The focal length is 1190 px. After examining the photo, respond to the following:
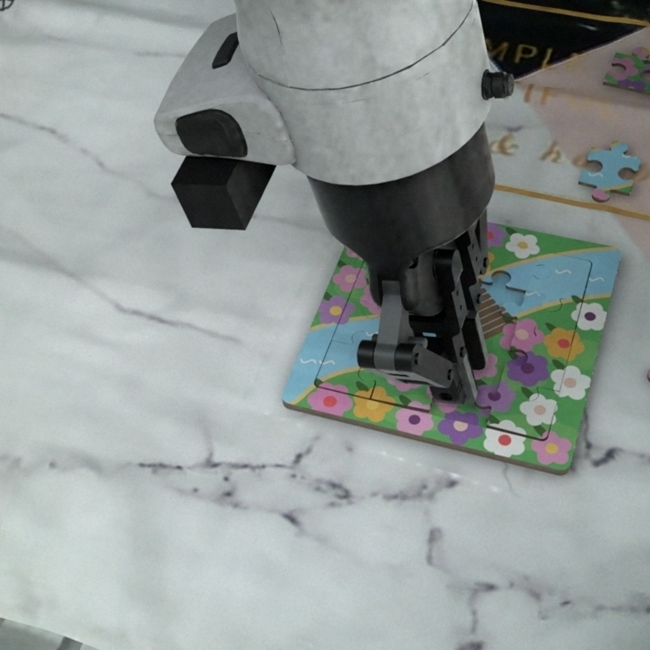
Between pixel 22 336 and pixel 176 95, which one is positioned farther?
pixel 22 336

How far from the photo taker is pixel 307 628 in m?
0.535

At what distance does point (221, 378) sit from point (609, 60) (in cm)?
33.5

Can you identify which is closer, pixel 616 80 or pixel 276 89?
pixel 276 89

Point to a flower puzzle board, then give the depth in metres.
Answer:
(605, 261), 0.648 metres

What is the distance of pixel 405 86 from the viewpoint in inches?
16.15

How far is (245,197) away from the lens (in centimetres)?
48.0

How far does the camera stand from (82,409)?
24.27 inches

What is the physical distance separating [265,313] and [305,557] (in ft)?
0.489

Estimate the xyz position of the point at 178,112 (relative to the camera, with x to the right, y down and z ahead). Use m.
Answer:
(-0.057, -0.083, 0.460)

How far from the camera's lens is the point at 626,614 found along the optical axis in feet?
1.711

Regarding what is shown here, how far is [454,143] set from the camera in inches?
17.20

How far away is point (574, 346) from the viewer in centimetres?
61.4

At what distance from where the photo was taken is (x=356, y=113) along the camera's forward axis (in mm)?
415

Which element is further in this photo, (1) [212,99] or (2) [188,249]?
(2) [188,249]

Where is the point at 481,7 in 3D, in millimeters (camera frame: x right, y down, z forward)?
(105, -214, 799)

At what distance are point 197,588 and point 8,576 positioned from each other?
0.297 feet

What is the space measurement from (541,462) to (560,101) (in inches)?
10.36
